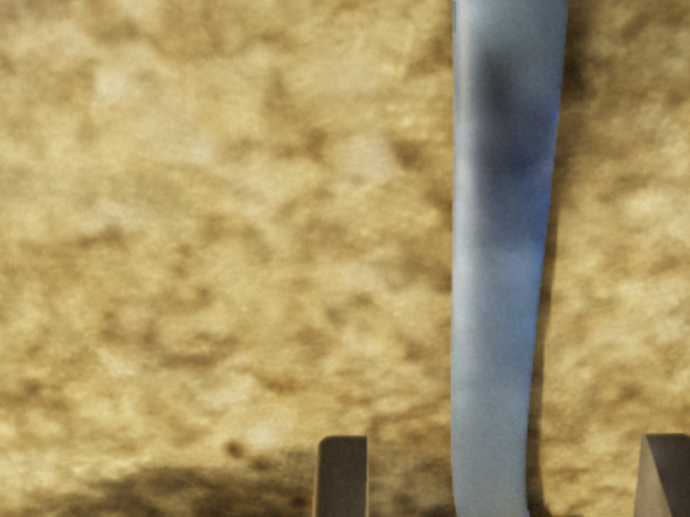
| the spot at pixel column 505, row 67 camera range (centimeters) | 17.4 |
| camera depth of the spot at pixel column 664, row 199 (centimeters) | 19.9 |
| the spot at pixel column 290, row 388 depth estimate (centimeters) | 23.1 |
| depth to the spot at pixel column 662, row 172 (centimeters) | 19.5 |
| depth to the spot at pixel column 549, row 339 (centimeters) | 22.1 |
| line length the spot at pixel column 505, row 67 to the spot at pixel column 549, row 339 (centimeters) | 6.8 |
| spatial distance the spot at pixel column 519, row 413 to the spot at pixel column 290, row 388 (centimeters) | 4.7 |
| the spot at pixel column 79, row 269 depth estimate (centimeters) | 21.0 |
